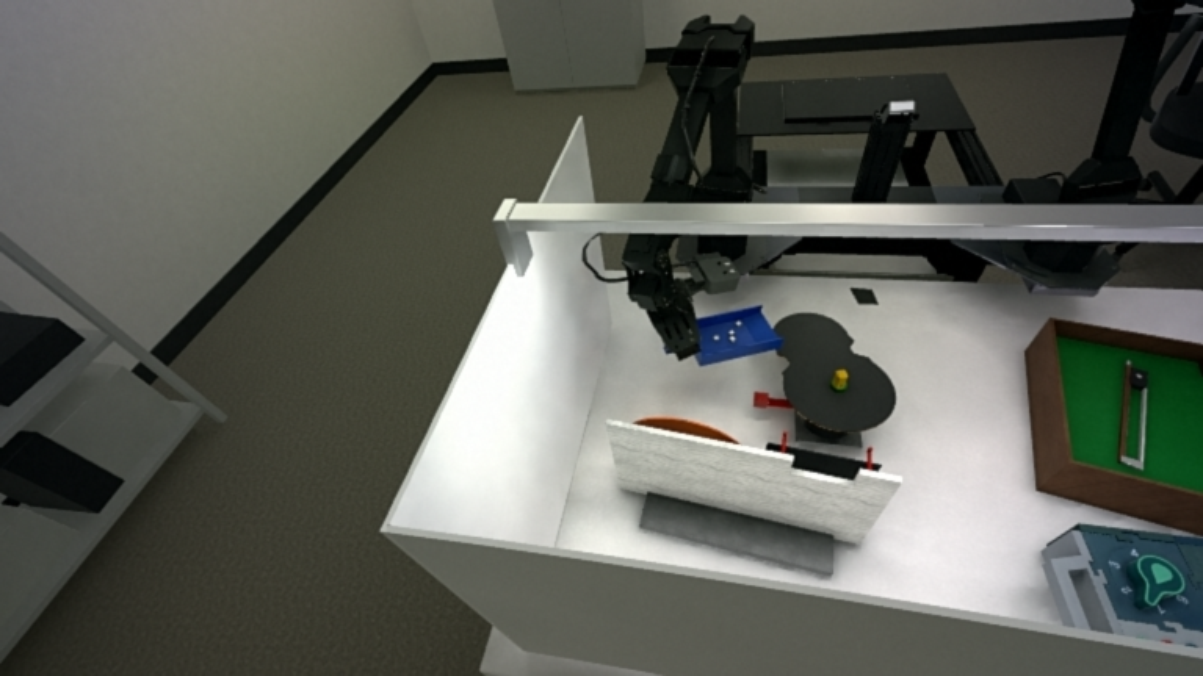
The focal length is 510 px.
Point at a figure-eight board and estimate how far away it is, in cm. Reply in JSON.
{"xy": [820, 355], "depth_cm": 86.6}
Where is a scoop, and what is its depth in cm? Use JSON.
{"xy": [752, 337], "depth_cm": 85.1}
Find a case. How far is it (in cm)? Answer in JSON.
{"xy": [1065, 457], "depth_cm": 71.3}
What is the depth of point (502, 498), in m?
0.581
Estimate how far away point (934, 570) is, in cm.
71.8
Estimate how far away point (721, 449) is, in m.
0.667
